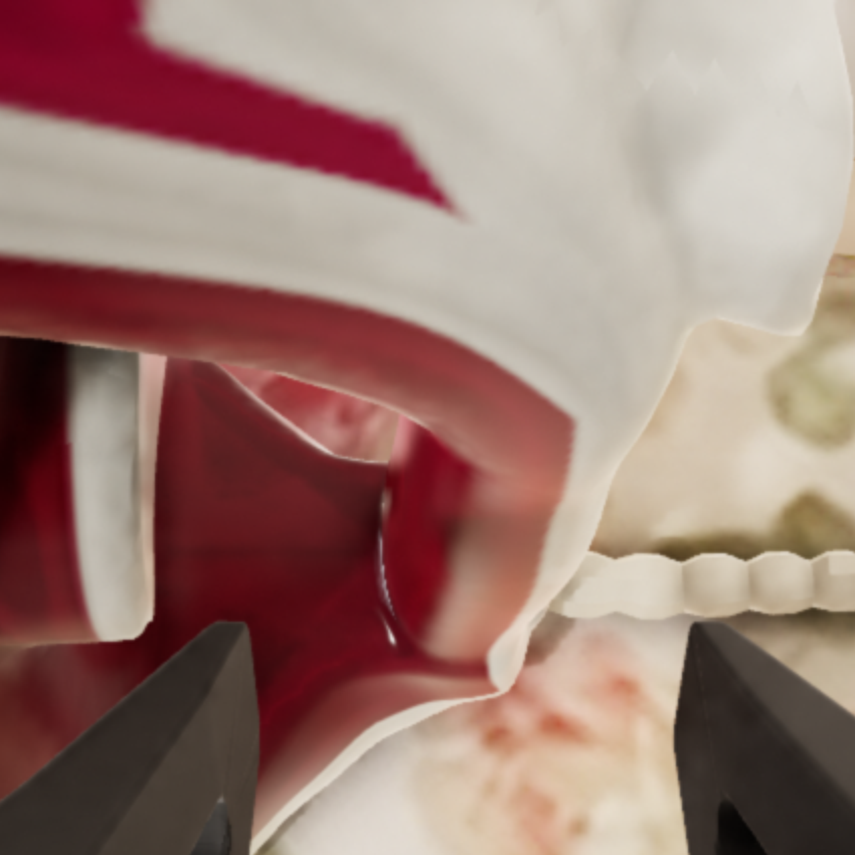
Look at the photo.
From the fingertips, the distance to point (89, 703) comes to 3 inches.
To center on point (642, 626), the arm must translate right.
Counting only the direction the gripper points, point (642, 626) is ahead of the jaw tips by 3 inches.
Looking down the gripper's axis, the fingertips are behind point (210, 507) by 3 inches.
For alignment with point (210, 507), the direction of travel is left.
